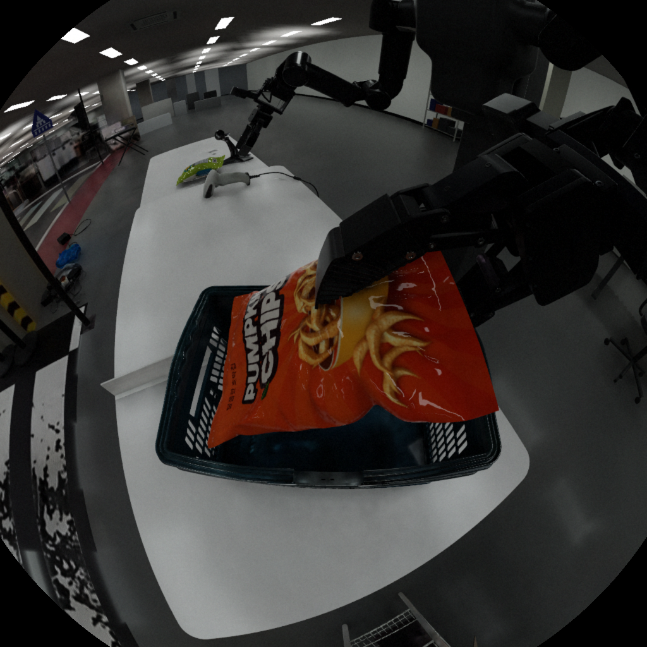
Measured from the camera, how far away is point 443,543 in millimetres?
250

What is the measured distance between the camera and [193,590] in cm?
19.7

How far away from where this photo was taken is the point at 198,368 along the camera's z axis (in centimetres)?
26.7

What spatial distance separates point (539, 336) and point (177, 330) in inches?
76.60

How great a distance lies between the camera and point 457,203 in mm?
95

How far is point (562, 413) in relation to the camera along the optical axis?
3.421 feet

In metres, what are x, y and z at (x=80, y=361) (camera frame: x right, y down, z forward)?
(-1.549, 0.244, 1.192)

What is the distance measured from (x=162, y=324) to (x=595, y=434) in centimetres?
216.2

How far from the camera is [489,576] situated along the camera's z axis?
1.994ft

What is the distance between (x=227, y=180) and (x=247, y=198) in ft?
0.39

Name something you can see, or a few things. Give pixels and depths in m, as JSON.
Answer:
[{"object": "white barcode scanner", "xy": [229, 177], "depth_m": 0.755}, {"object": "white wire rack", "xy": [400, 594], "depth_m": 0.604}, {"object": "green snack bag", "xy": [202, 167], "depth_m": 0.918}, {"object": "black scanner stand", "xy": [237, 157], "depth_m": 1.075}, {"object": "white divider strip", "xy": [131, 380], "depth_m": 0.357}, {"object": "orange snack bag", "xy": [386, 344], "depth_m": 0.126}]

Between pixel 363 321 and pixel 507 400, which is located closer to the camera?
pixel 363 321

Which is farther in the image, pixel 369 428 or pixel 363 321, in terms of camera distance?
pixel 369 428

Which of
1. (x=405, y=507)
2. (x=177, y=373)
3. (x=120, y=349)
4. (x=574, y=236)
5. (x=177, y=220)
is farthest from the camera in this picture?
(x=177, y=220)

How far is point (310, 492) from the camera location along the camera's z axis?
0.30m

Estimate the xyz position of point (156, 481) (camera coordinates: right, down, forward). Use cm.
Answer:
(-24.5, 23.1, 29.0)

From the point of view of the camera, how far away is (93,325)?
135.6cm

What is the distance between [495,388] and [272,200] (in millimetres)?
1339
